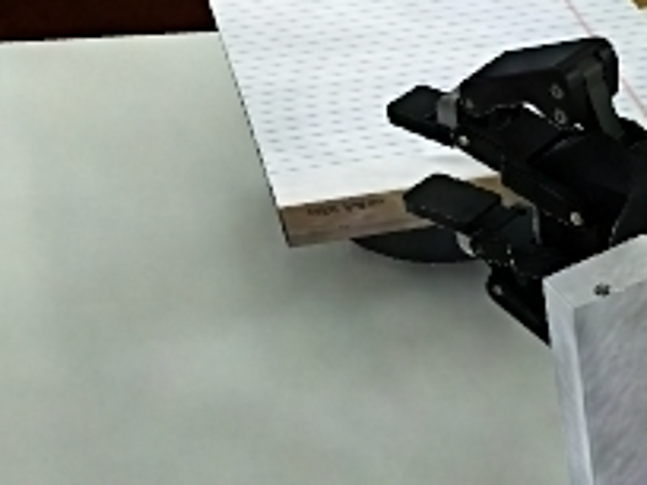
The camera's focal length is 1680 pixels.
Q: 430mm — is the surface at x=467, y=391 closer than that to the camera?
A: no
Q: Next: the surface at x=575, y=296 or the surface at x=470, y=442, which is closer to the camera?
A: surface at x=575, y=296
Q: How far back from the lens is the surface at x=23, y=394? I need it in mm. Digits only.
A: 791
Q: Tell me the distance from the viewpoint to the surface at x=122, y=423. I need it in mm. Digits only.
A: 771
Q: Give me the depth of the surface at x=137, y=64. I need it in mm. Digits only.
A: 1040
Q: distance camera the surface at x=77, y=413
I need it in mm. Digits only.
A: 778
